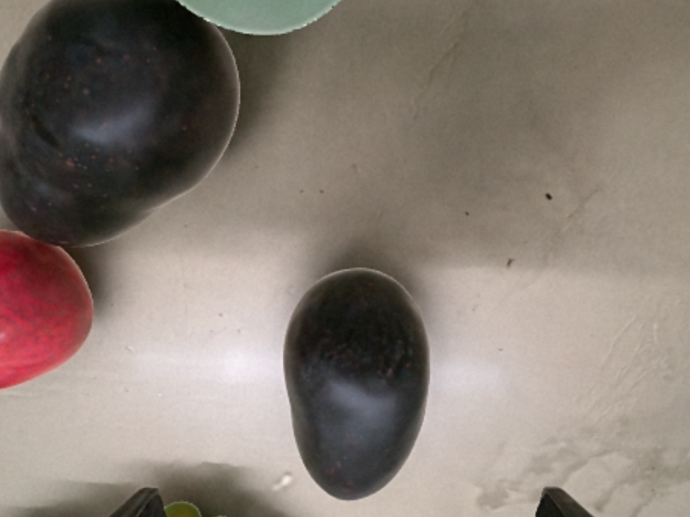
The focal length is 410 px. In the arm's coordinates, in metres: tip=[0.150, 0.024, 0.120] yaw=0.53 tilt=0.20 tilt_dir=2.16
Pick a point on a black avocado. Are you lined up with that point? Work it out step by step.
Black avocado: pixel (337, 433)
Going straight down, the gripper lands at: (355, 413)
Gap right in the picture ≈ -0.006 m
Gap up in the picture ≈ -0.008 m
Picture right, in the arm's axes = (cos(yaw), sin(yaw)) = (cos(0.53), sin(0.53)) = (0.863, 0.506)
Picture up, in the arm's axes = (-sin(yaw), cos(yaw)) = (-0.506, 0.863)
Move = gap right × picture right + gap up × picture up = -0.006 × (0.863, 0.506) + (-0.008) × (-0.506, 0.863) = (-0.001, -0.010) m
Goal = tip + move = (0.150, 0.024) + (-0.001, -0.010) = (0.149, 0.014) m
Length of the move = √((-0.001)² + (-0.010)²) = 0.010 m
Lined up (within 0.02 m)? 0.010 < 0.02, so yes
